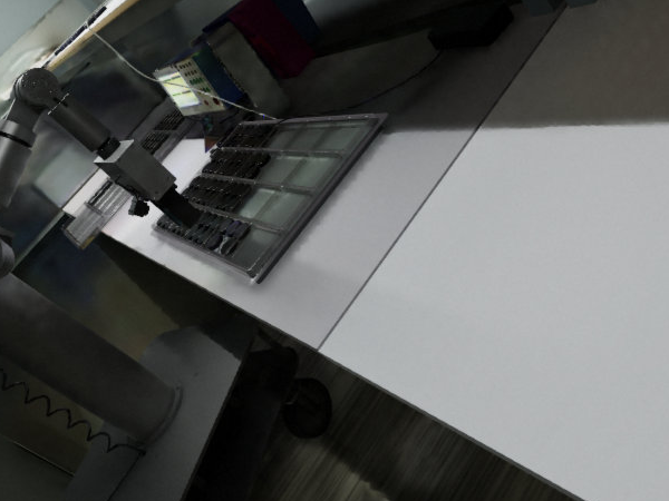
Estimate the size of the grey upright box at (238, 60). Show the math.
Actual size ~ 21.8 cm
Edge pixels: (216, 30), (280, 116)
Size in the image = sqrt((280 - 216)**2 + (116 - 30)**2) = 107 px
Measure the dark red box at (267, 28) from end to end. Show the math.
Actual size ~ 19.5 cm
Edge pixels: (242, 0), (303, 69)
Size in the image = sqrt((303 - 242)**2 + (69 - 0)**2) = 92 px
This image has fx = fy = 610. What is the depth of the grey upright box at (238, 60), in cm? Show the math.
Depth = focal length * actual size / size in the image = 610 * 21.8 / 107 = 124.3 cm
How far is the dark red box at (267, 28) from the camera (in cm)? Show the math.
Depth = focal length * actual size / size in the image = 610 * 19.5 / 92 = 129.3 cm
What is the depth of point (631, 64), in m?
0.623
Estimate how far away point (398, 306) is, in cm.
61.0
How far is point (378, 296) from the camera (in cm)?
64.2
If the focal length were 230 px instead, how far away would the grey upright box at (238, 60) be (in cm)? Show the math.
Depth = focal length * actual size / size in the image = 230 * 21.8 / 107 = 46.9 cm
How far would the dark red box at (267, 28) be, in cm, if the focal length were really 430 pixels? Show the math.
Depth = focal length * actual size / size in the image = 430 * 19.5 / 92 = 91.1 cm
